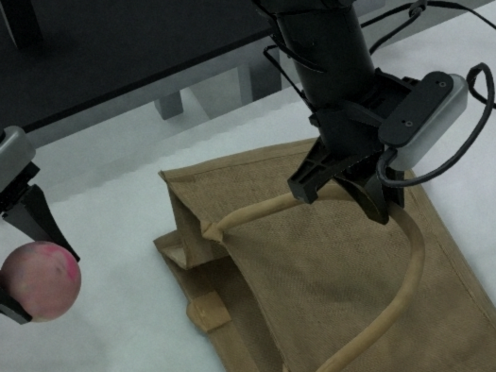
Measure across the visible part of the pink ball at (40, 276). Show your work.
True size ≈ 6.5 cm
Edge pixels: (16, 248), (68, 308)
Size in pixels = √((68 - 16)² + (308 - 248)²) = 79 px
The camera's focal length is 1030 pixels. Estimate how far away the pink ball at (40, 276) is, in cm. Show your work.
Depth = focal length · true size / size in pixels = 1030 · 6.5 / 79 = 84.7 cm
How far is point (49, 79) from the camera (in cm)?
108.9
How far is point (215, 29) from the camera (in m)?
1.12
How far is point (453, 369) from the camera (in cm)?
91.7
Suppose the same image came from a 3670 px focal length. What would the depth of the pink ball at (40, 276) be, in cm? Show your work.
Depth = focal length · true size / size in pixels = 3670 · 6.5 / 79 = 302.0 cm
